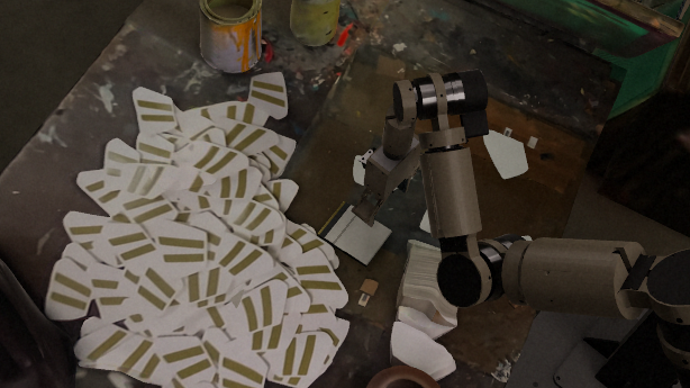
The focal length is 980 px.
At what distance from the camera does the plastic bottle at pixel (308,0) appear? 1.70 meters.
how much behind the spot at (683,370) is the open paint can at pixel (221,50) 0.50 meters.
Check whether the small white-grey block at pixel (361,244) lies at a greater depth than the spot at (647,80). True or false? False.
